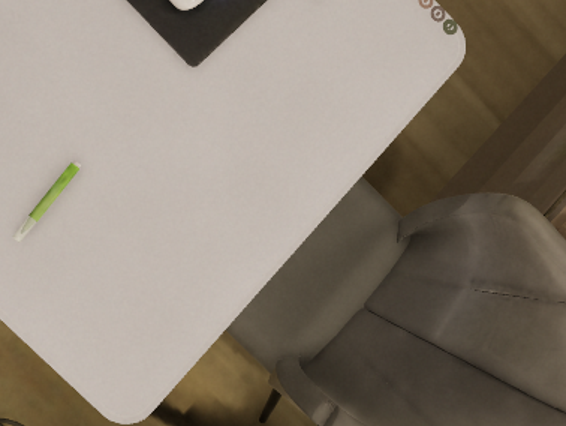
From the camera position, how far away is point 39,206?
5.189 feet

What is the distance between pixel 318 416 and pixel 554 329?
0.362 metres

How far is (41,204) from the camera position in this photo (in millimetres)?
1582

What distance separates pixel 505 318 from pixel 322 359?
32.0 centimetres

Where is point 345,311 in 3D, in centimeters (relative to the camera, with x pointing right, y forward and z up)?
(10.3, 201.8, -16.2)

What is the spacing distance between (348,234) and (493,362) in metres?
0.353

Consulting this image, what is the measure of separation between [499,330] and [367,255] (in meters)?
0.297

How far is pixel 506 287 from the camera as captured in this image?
1843mm

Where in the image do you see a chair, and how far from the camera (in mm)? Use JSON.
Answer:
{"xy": [427, 333], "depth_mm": 1909}

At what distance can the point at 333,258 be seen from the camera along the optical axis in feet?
6.617

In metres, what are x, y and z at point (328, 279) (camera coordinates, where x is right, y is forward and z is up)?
(0.076, 2.013, -0.110)

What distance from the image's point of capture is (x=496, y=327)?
72.11 inches

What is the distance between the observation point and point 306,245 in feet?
6.576

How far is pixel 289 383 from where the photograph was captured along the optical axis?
1.843m

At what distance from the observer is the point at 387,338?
6.383ft
